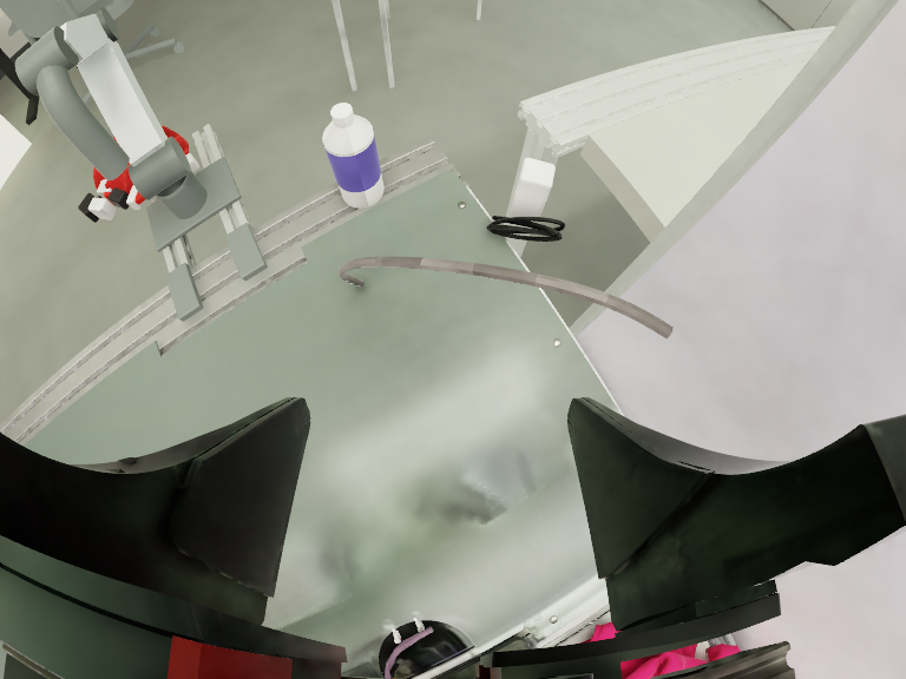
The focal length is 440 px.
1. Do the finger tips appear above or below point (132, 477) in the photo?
above
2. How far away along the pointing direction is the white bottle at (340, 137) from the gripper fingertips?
30.4cm
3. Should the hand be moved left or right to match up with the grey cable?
right
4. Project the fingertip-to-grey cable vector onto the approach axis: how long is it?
6.1cm
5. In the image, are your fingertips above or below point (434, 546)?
above
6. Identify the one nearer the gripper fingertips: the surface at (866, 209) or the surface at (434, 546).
the surface at (866, 209)
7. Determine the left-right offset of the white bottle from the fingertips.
left 9.0cm
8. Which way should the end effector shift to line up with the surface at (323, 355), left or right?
left
